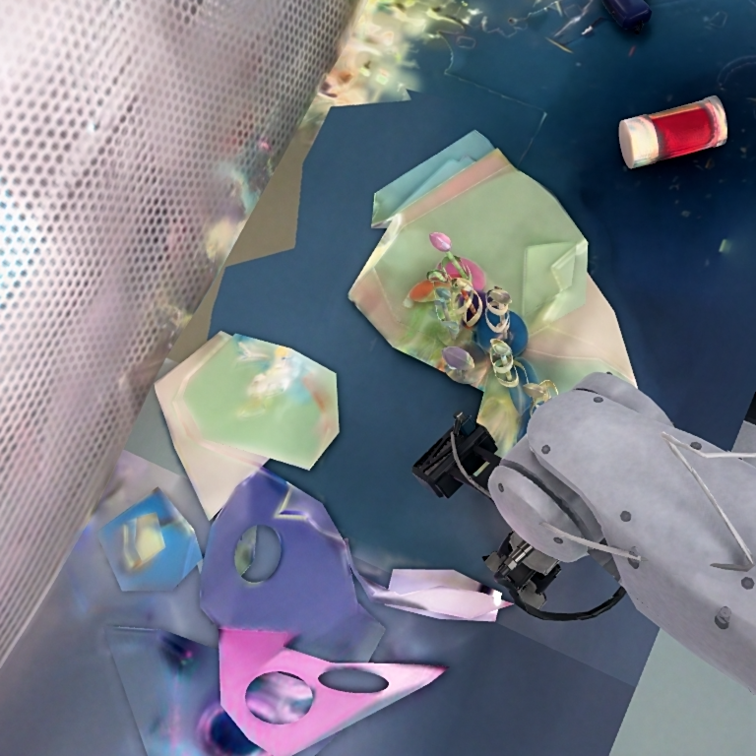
**Estimate how far from the lens the lilac paper sheet seen at x=423, y=589 is.**
713 mm

**I'm wondering whether the blue paper sheet seen at x=141, y=552 is less wide than 150 mm. Yes or no?**
yes

**What's the camera depth reading for the blue paper sheet seen at x=141, y=552?**
778 mm

